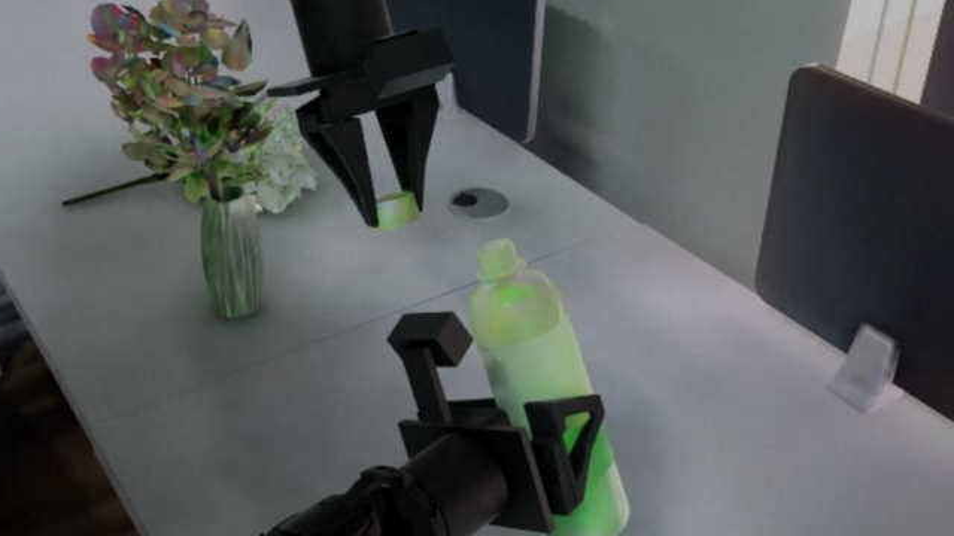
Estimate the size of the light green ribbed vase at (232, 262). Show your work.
Physical span ≈ 12.7 cm
Opposite edges: (232, 184), (232, 317)
Apparent span = 317 − 184 = 133 px
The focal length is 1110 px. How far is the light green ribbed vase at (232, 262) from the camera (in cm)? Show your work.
Distance from the camera = focal length × physical span ÷ apparent span = 1110 × 12.7 ÷ 133 = 106.0 cm
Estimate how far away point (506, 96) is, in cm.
130.6
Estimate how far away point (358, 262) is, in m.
1.130
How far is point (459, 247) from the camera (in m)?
1.150
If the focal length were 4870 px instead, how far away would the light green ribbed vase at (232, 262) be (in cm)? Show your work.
Distance from the camera = focal length × physical span ÷ apparent span = 4870 × 12.7 ÷ 133 = 465.0 cm
